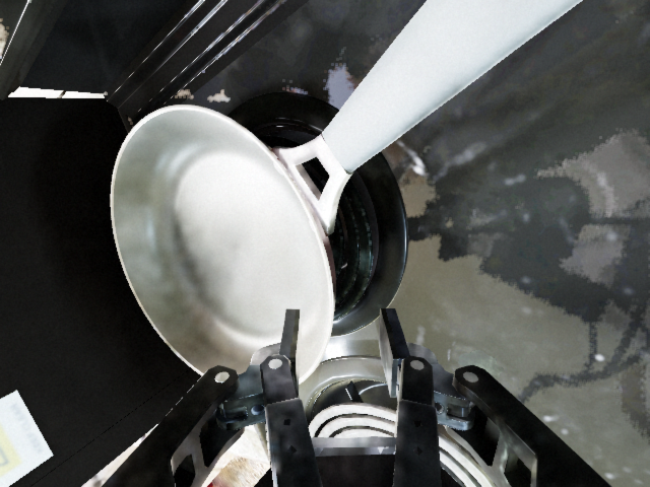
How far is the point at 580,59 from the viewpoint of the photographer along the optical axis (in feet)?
0.48

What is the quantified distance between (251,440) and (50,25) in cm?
53.3

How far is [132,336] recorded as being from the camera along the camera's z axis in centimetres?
34.1

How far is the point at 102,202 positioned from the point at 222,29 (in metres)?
0.21

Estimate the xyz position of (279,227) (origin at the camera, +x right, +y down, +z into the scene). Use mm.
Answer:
(-32, -11, 243)

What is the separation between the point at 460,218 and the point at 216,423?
15.9 centimetres

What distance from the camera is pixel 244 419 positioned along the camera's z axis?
127 mm

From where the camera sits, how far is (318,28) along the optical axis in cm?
20.4

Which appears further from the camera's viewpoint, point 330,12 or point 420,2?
point 330,12

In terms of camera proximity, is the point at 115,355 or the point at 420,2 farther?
the point at 115,355

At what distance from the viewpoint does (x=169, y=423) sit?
0.11 meters

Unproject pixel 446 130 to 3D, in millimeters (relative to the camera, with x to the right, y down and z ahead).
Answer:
(66, -61, 185)

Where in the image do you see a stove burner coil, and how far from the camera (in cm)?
(353, 216), 21.6 cm

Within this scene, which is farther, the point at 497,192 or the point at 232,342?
the point at 232,342

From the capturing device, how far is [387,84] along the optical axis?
0.390ft

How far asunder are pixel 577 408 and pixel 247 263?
0.766 ft

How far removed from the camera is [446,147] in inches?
7.40

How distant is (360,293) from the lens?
233 millimetres
